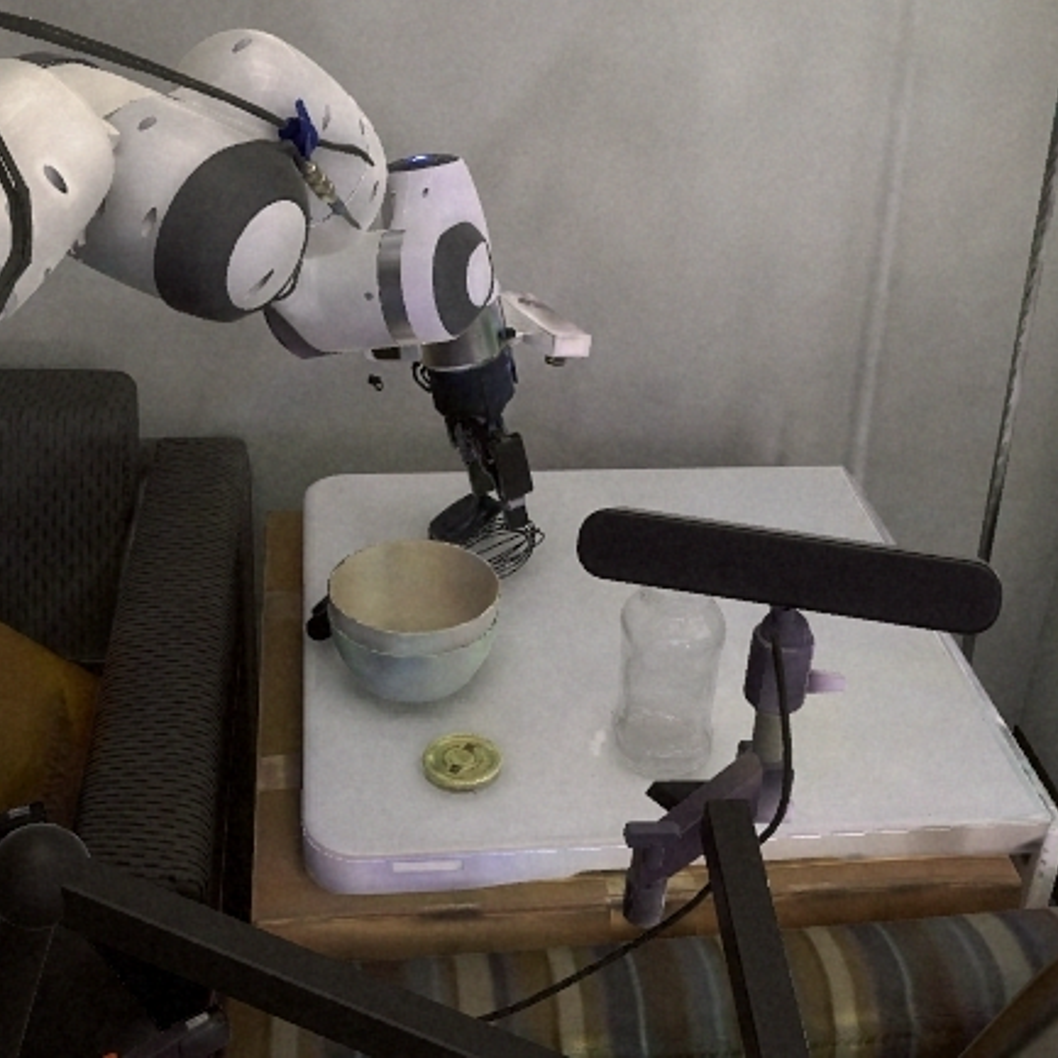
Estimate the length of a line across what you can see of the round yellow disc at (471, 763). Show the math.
Physical span ≈ 6.5 cm
Edges: (422, 763), (503, 763)
Span in pixels = 503 - 422 = 81 px
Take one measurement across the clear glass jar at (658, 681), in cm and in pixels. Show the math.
Physical span ≈ 7.9 cm
Edges: (618, 678), (715, 687)
Span in pixels = √((715 - 618)² + (687 - 678)²) = 97 px
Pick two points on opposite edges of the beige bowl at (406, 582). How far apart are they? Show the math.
Physical span ≈ 14.8 cm
Edges: (328, 597), (500, 597)
Span in pixels = 500 - 328 = 172 px
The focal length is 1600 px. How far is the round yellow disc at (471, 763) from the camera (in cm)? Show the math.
Depth = focal length × physical span / span in pixels = 1600 × 6.5 / 81 = 128.4 cm
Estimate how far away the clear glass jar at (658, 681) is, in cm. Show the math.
Depth = focal length × physical span / span in pixels = 1600 × 7.9 / 97 = 130.3 cm
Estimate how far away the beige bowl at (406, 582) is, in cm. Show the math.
Depth = focal length × physical span / span in pixels = 1600 × 14.8 / 172 = 137.7 cm
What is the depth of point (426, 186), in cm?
131.2
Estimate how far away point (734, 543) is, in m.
0.659
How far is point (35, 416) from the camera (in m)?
1.684
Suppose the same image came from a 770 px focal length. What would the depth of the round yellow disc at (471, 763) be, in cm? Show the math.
Depth = focal length × physical span / span in pixels = 770 × 6.5 / 81 = 61.8 cm
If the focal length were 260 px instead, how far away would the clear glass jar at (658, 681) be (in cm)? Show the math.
Depth = focal length × physical span / span in pixels = 260 × 7.9 / 97 = 21.2 cm
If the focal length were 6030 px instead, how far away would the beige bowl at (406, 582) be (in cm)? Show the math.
Depth = focal length × physical span / span in pixels = 6030 × 14.8 / 172 = 518.9 cm
